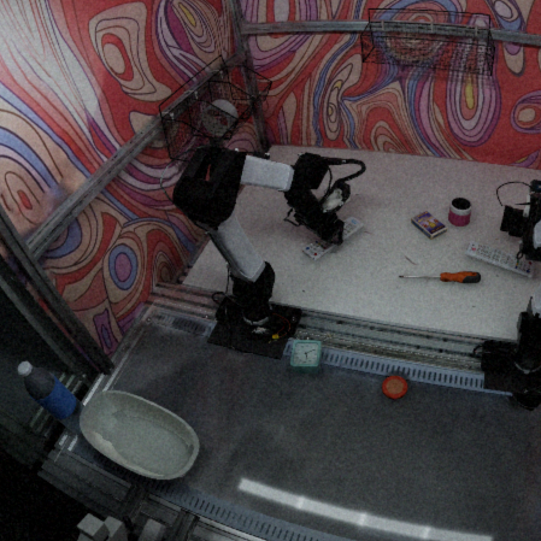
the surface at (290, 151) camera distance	148.4 centimetres
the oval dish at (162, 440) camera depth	80.6 centimetres
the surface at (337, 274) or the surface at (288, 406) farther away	the surface at (337, 274)
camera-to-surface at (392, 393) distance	79.1 centimetres
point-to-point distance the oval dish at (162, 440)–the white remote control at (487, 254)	86.3 centimetres
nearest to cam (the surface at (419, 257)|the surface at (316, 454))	the surface at (316, 454)
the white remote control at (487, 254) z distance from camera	96.5 centimetres
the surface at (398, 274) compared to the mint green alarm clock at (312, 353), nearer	the mint green alarm clock at (312, 353)
